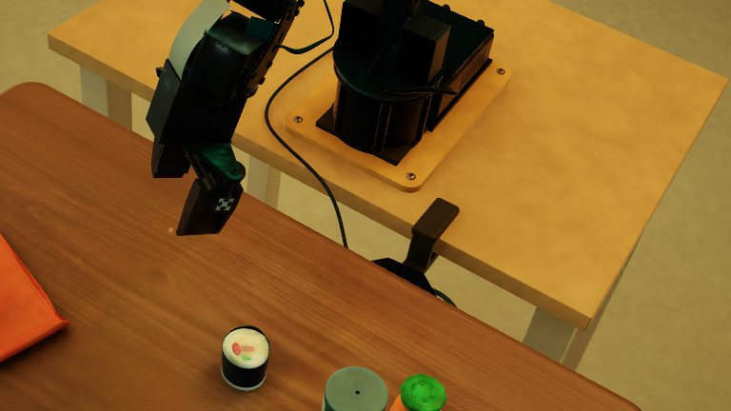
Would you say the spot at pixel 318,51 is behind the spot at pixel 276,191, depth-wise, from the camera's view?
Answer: no
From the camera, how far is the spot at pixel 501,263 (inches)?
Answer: around 33.8 inches
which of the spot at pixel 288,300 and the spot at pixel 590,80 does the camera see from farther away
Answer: the spot at pixel 590,80
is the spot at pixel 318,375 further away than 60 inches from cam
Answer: no
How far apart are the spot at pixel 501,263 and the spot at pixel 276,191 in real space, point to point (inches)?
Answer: around 30.0 inches
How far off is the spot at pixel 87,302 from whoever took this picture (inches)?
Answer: around 29.7 inches
